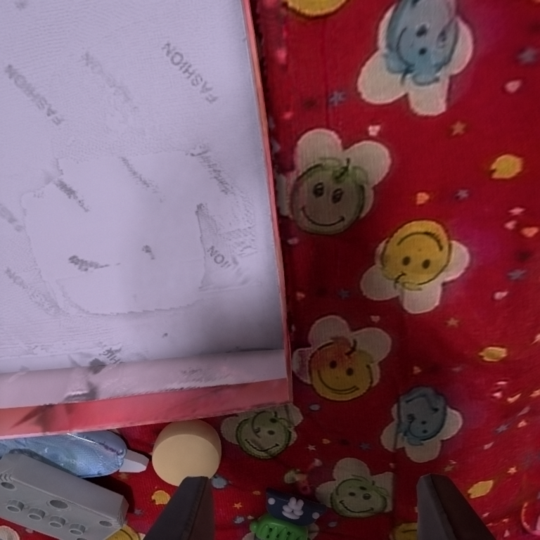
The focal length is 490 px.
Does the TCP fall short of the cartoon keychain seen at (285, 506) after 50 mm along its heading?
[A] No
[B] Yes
[B]
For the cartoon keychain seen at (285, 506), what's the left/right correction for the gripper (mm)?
5 mm to the left.
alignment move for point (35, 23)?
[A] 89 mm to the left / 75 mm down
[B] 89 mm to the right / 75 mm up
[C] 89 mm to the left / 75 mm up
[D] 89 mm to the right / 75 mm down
[C]
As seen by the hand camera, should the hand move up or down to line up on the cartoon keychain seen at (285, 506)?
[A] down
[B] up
[A]
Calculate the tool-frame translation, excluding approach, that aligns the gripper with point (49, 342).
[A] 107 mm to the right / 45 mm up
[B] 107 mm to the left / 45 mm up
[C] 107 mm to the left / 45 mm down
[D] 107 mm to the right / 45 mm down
[C]
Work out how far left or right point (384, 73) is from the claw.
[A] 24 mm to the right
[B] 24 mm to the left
[A]
